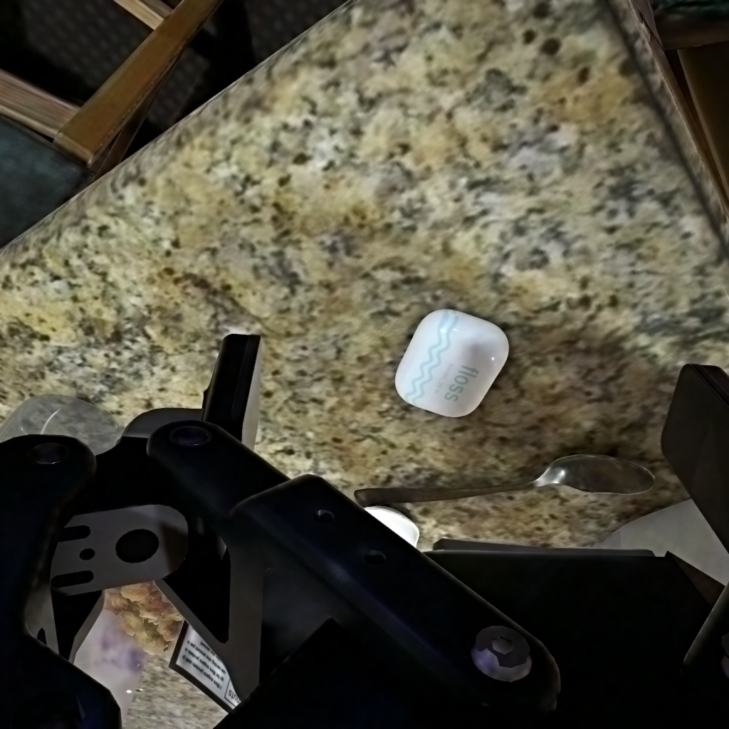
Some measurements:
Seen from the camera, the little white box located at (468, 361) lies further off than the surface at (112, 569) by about 24.9 centimeters.
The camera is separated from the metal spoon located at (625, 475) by 41.7 centimeters.
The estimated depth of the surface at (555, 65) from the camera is 28.4 centimeters.
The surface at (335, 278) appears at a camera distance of 36.6 centimeters.
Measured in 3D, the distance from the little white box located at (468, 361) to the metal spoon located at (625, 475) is 12.4 centimeters.
